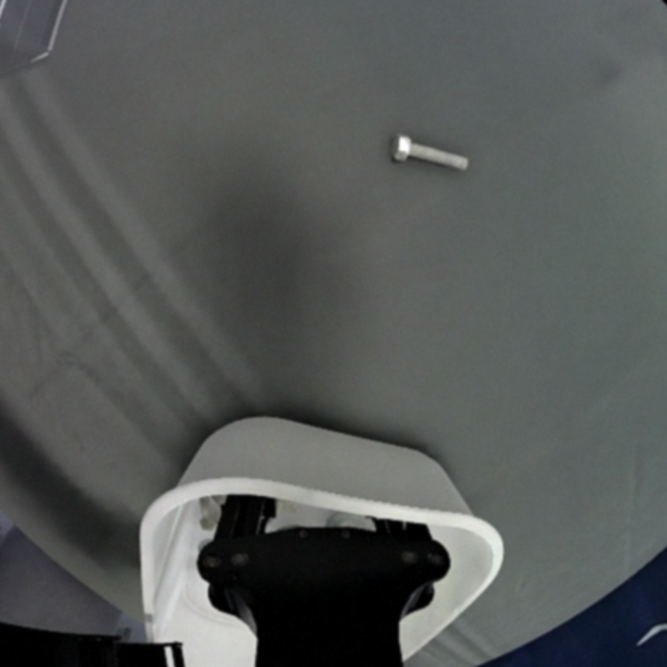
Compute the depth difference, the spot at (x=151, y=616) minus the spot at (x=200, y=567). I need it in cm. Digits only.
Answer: 3.4
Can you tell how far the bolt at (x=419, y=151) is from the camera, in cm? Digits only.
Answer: 13.1
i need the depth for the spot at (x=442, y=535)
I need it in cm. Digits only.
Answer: 17.8
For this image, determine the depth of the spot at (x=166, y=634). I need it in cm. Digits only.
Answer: 17.1
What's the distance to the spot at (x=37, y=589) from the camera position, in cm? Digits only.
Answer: 18.5
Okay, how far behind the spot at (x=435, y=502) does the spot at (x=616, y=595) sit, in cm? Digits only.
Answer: 15.3
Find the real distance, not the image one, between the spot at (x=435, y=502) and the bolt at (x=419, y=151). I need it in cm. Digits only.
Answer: 14.0
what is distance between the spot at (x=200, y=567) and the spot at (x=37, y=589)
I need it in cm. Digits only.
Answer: 27.9
